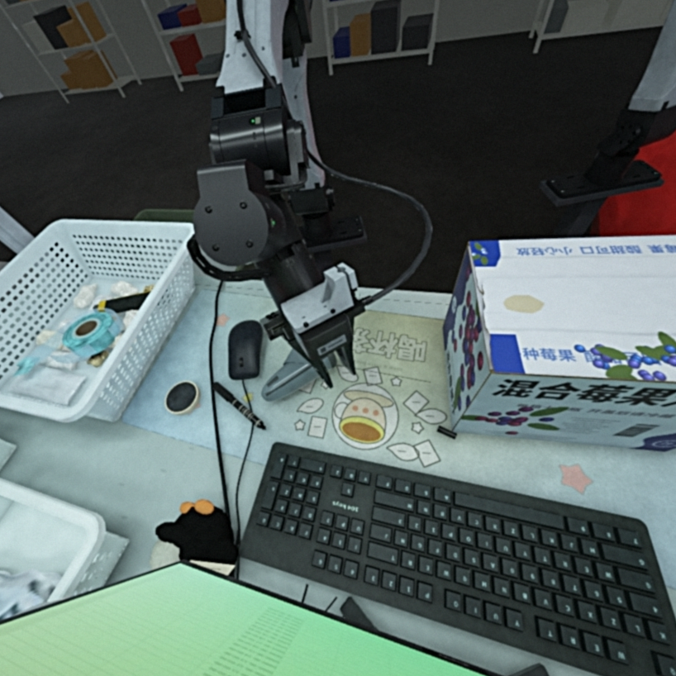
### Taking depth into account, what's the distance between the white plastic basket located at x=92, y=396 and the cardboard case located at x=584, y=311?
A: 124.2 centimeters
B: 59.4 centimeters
B

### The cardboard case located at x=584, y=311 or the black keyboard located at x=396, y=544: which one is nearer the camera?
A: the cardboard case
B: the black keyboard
A

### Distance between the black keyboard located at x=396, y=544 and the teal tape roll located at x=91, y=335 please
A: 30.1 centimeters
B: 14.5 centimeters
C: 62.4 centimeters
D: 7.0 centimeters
C

